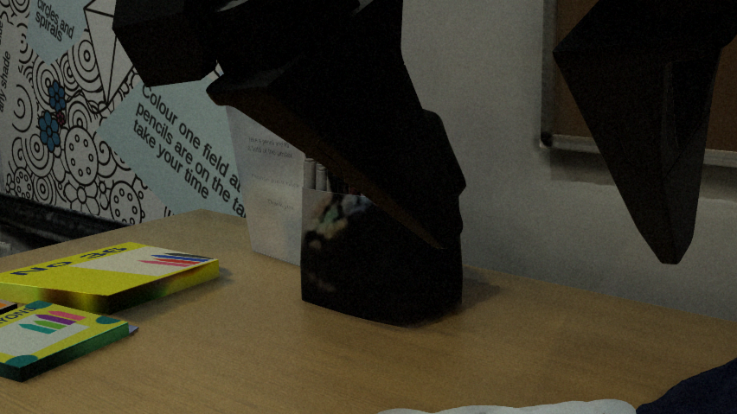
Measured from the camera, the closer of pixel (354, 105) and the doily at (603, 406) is pixel (354, 105).
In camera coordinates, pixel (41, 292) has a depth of 43.7 in.
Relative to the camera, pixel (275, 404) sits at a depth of 32.9 in.
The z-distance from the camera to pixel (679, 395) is 31.8 in.
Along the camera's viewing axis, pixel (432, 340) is 38.7 in out.
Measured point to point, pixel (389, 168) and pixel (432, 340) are 30.2 in apart.
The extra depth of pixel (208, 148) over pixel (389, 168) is 55.3 in.
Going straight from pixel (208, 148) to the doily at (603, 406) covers 41.8 in.
